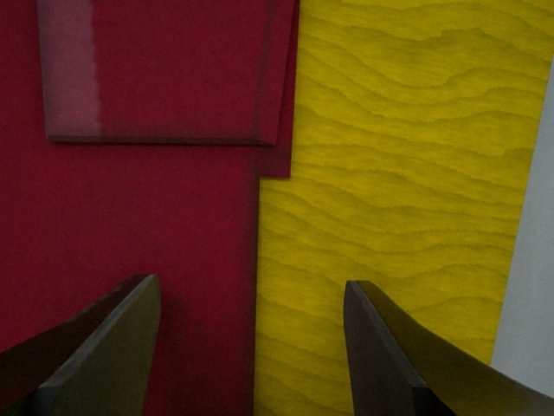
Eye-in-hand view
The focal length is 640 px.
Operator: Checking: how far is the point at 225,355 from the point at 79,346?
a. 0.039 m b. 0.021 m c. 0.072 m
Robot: c. 0.072 m
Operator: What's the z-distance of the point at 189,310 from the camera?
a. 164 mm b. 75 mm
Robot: a. 164 mm
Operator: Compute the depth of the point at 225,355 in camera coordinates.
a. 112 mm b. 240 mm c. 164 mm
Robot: c. 164 mm
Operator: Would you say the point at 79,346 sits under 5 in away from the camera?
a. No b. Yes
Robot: b. Yes
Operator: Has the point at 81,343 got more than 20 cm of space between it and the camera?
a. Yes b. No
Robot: b. No
